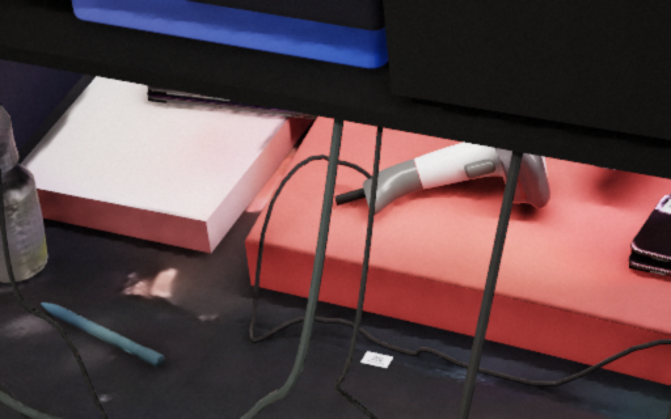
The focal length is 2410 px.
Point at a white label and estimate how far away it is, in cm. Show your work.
Position in the image: (370, 356)
Opposite edges: (364, 356), (390, 362)
Span in the image = √((390 − 364)² + (362 − 356)²) = 27 px
Actual span ≈ 2.2 cm
Distance from the camera = focal length × actual span / span in the image = 2410 × 2.2 / 27 = 196.4 cm
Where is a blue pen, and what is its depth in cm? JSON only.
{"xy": [71, 316], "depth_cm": 200.9}
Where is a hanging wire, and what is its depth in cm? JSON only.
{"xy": [475, 369], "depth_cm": 149.7}
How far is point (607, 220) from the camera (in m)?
1.972
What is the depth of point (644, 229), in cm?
193.1
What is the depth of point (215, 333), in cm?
199.0
